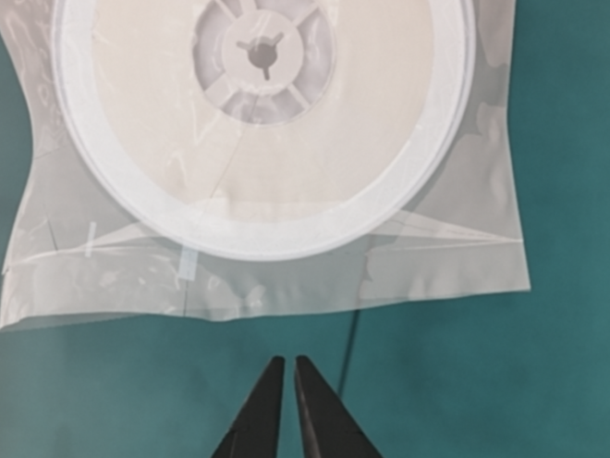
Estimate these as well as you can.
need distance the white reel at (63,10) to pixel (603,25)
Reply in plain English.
The segment joining the white reel at (63,10) and pixel (603,25) has a length of 0.24 m.

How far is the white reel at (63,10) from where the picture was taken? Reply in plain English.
Seen from the camera, the white reel at (63,10) lies at a depth of 0.16 m.

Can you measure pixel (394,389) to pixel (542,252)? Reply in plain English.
The real-world distance between pixel (394,389) and pixel (542,252) is approximately 0.10 m.

